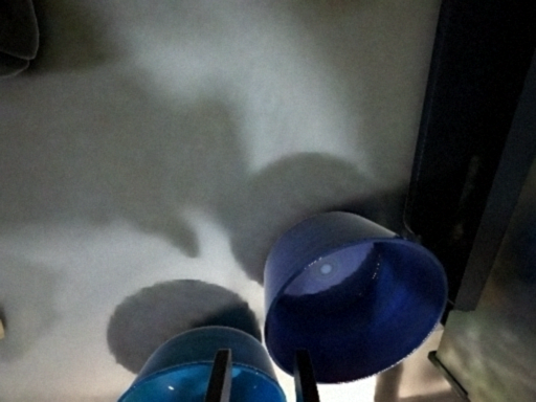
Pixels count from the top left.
From the wrist camera view, how far is the dark blue cup from the fingertips, in centimeters?

10.1 centimeters

Sideways and up-down adjustment to point the claw at the spot at (393, 0), in centimeters?

Right 7.0 centimeters and up 18.1 centimeters

Give the lateral move that would center the gripper on the spot at (129, 294). (Unit: centimeters)

Left 10.1 centimeters

Determine whether the spot at (123, 211) is within 5 centimeters of the end-effector fingertips.

No

